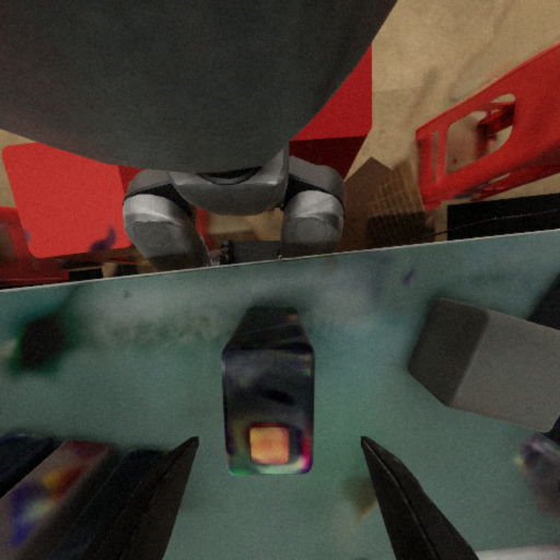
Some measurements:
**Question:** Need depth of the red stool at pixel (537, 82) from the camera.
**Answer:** 49.8 cm.

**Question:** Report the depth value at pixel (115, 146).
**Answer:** 8.7 cm.

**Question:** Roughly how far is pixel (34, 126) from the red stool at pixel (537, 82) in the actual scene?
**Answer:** 99.5 cm.

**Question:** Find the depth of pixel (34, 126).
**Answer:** 7.2 cm.

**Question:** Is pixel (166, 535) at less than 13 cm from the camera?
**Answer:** Yes.

